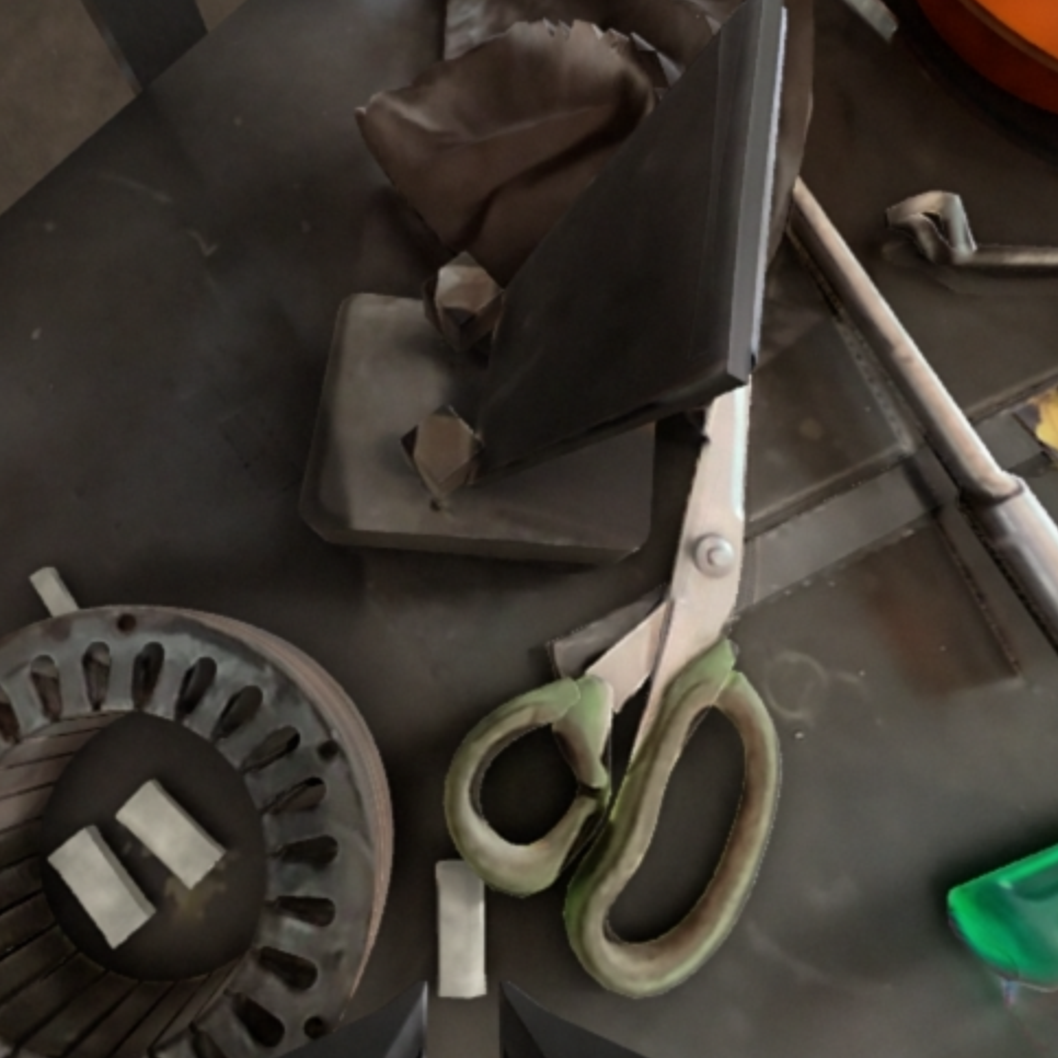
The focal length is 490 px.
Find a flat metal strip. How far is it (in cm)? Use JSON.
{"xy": [905, 489], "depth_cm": 15.6}
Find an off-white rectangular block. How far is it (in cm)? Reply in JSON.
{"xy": [463, 892], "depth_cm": 13.6}
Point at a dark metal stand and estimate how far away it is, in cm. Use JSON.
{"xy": [568, 415], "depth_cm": 8.9}
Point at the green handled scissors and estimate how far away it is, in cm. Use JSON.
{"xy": [704, 572], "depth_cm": 14.7}
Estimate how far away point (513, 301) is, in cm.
12.0
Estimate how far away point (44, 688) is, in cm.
12.4
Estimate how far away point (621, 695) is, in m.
0.14
